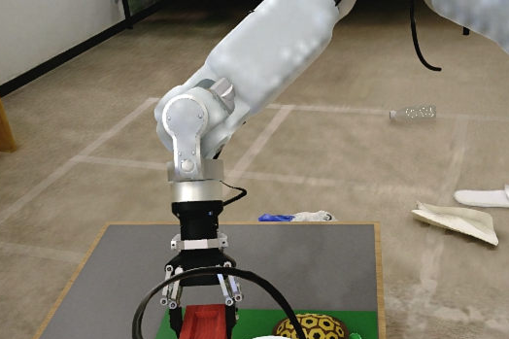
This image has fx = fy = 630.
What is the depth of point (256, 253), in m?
1.29
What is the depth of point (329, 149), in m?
2.23
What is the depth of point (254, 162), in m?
2.19
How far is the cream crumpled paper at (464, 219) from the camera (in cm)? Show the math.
True size ≈ 22.9 cm
Edges: (416, 204), (493, 229)
Size in pixels = √((493 − 416)² + (229 − 204)²) = 81 px
Depth = focal length × true size ÷ size in pixels = 630 × 22.9 ÷ 81 = 178.1 cm
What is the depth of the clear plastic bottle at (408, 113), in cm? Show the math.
True size ≈ 17.3 cm
Edges: (389, 115), (436, 111)
Size in pixels = √((436 − 389)² + (115 − 111)²) = 47 px
Depth = focal length × true size ÷ size in pixels = 630 × 17.3 ÷ 47 = 231.9 cm
